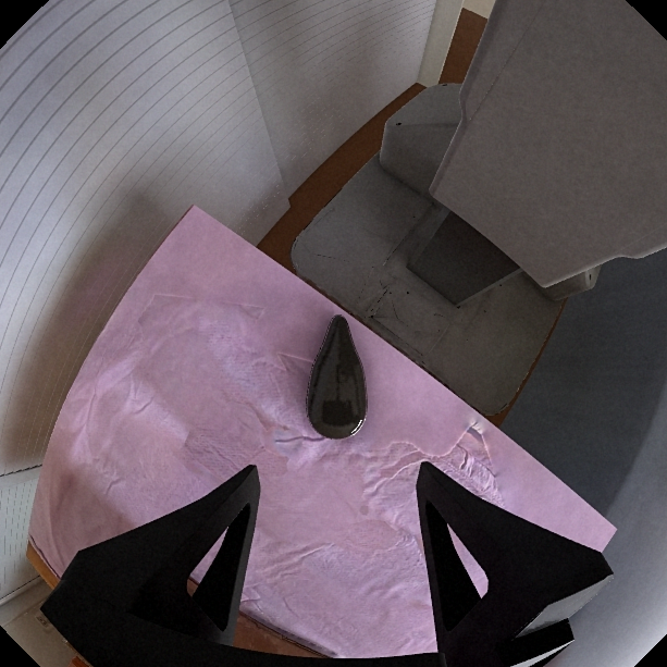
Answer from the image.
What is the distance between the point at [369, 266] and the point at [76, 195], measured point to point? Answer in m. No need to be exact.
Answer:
0.47 m
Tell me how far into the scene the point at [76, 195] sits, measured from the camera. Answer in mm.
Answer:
254 mm
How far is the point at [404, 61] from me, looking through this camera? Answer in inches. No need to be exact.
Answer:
27 in
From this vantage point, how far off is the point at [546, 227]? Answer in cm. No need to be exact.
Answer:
20 cm
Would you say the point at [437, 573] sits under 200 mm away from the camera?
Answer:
yes
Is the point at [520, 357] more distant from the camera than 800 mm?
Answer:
no
